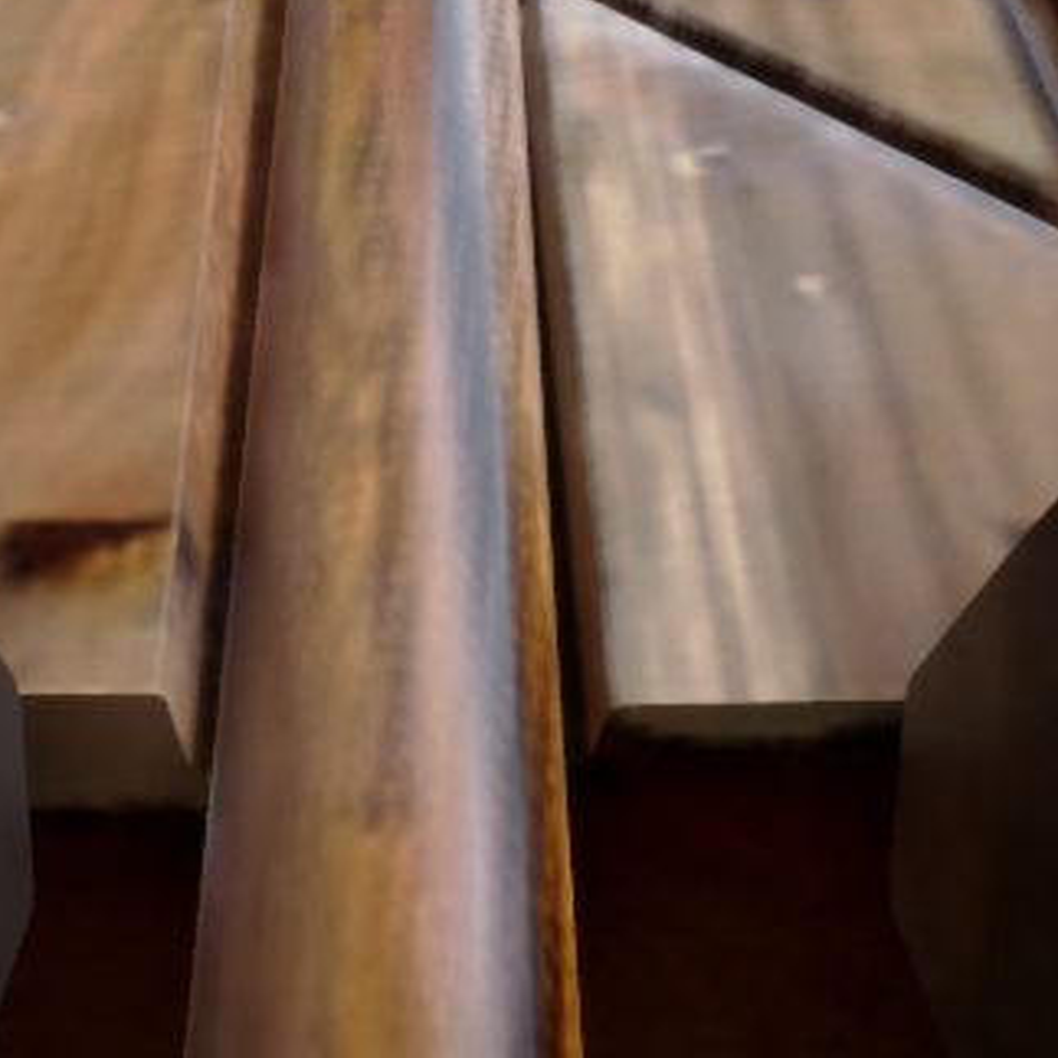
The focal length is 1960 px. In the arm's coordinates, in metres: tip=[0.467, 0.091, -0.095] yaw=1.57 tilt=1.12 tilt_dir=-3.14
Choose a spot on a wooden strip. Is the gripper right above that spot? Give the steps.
Wooden strip: pixel (397, 676)
Spot straight below the gripper: (461, 829)
Gap right in the image ≈ -0.003 m
Gap up in the image ≈ 0.009 m
Image right, in the arm's axes = (cos(yaw), sin(yaw)) = (cos(1.57), sin(1.57)) = (0.001, 1.000)
Image up, in the arm's axes = (-sin(yaw), cos(yaw)) = (-1.000, 0.001)
Move = gap right × image right + gap up × image up = -0.003 × (0.001, 1.000) + 0.009 × (-1.000, 0.001) = (-0.009, -0.003) m
Target = tip + move = (0.467, 0.091) + (-0.009, -0.003) = (0.458, 0.088) m
Distance to move = √((-0.009)² + (-0.003)²) = 0.009 m
Lined up (within 0.02 m)? 0.009 < 0.02, so yes
